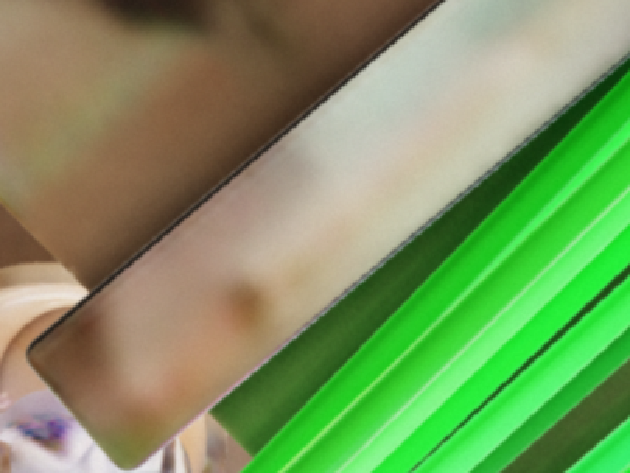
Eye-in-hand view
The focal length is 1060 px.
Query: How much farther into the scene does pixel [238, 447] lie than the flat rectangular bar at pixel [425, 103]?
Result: Looks like 831 mm.
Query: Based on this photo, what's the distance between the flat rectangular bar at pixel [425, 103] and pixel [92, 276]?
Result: It's about 65 mm.
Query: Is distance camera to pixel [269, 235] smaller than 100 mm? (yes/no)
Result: No
